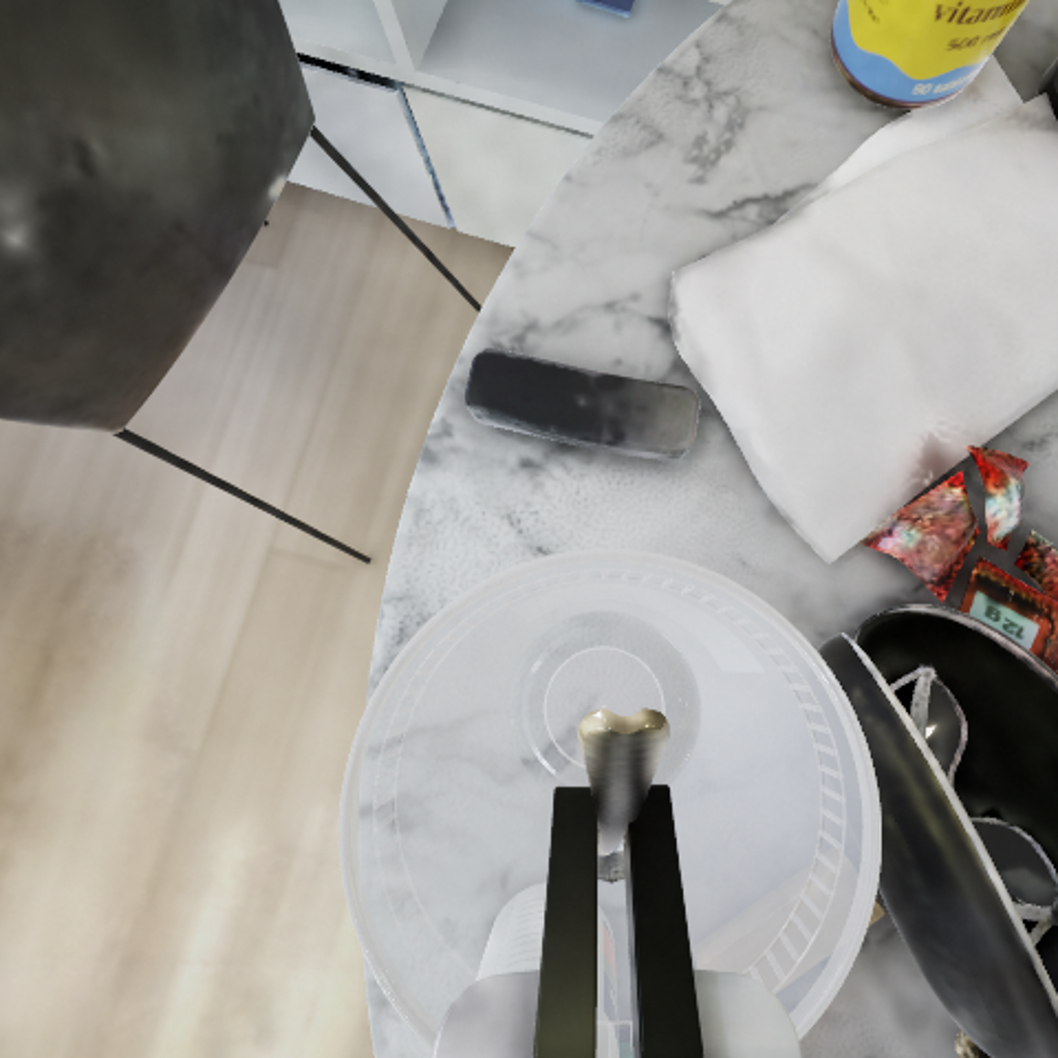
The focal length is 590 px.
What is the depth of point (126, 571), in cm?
101.6
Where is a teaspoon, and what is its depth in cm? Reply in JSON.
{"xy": [627, 746], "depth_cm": 5.0}
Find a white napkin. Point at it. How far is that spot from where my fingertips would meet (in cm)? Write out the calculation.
Where the fingertips would meet: pixel (612, 822), depth ≈ 10.2 cm
White napkin: pixel (827, 378), depth ≈ 27.8 cm
Ahead = object depth - fingertip depth = 27.8 - 10.2 = 17.6 cm
Right of the fingertips ≈ 10.5 cm
Down from the fingertips ≈ -12.2 cm
Total distance = sqrt(ahead^2 + right^2 + down^2) = sqrt(17.6^2 + 10.5^2 + (-12.2)^2) = 23.9 cm
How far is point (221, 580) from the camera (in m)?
1.014
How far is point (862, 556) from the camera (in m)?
0.274
